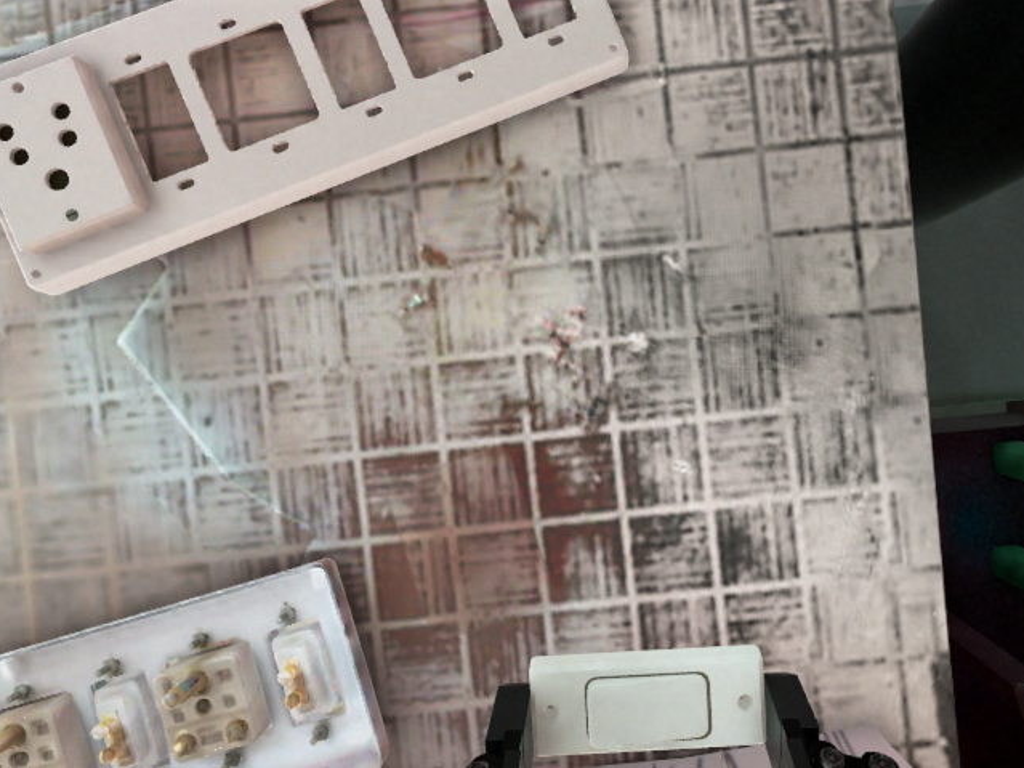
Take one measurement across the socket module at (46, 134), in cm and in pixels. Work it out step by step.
Actual size ≈ 5.8 cm
Edge pixels: (22, 73), (87, 235)
Apparent size = sqrt((87 - 22)^2 + (235 - 73)^2) = 175 px
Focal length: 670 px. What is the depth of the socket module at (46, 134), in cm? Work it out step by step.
Distance from the camera = focal length * actual size / apparent size = 670 * 5.8 / 175 = 22.2 cm
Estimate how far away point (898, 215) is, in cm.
25.9
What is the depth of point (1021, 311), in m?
0.789
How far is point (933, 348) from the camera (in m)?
0.790
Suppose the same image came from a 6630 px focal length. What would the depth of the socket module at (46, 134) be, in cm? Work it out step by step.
Distance from the camera = focal length * actual size / apparent size = 6630 * 5.8 / 175 = 219.7 cm
